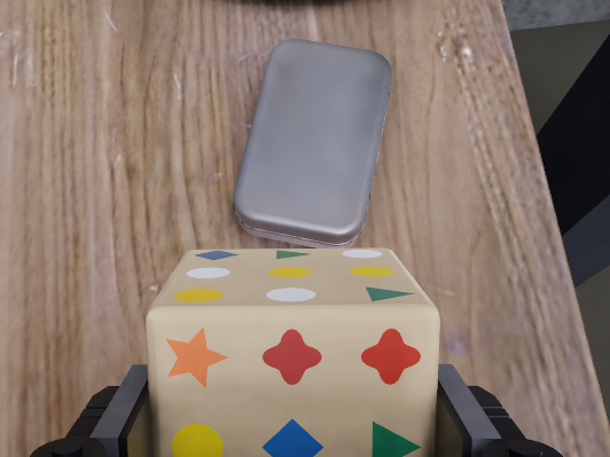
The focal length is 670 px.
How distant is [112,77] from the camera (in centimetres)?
33.9

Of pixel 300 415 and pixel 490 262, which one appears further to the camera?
pixel 490 262

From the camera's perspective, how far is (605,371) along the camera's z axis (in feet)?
3.793

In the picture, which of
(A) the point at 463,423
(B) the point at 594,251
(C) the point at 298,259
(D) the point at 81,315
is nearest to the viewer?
(A) the point at 463,423

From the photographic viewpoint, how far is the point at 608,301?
1199 millimetres

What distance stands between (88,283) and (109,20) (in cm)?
14.5

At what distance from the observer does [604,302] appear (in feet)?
3.930

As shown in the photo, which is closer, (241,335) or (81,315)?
(241,335)

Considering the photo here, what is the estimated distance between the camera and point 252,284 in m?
0.145

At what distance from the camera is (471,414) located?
4.86 inches

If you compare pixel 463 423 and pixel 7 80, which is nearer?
pixel 463 423

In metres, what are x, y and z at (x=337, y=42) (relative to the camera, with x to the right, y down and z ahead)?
(0.016, -0.095, 0.347)

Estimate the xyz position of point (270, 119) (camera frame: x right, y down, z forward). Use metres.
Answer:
(-0.016, -0.049, 0.304)

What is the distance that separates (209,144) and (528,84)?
1.157 meters

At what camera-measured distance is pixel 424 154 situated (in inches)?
12.82

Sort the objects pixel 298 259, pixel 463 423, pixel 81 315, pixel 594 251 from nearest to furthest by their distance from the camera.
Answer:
1. pixel 463 423
2. pixel 298 259
3. pixel 81 315
4. pixel 594 251

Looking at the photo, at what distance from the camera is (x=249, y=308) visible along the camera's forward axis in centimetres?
12.9

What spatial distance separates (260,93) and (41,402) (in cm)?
16.9

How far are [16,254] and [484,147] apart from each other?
0.746 feet

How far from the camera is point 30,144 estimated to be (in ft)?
1.065

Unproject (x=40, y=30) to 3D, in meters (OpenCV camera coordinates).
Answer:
(-0.140, -0.105, 0.348)

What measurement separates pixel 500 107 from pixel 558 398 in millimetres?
140

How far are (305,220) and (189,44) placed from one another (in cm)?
12.5
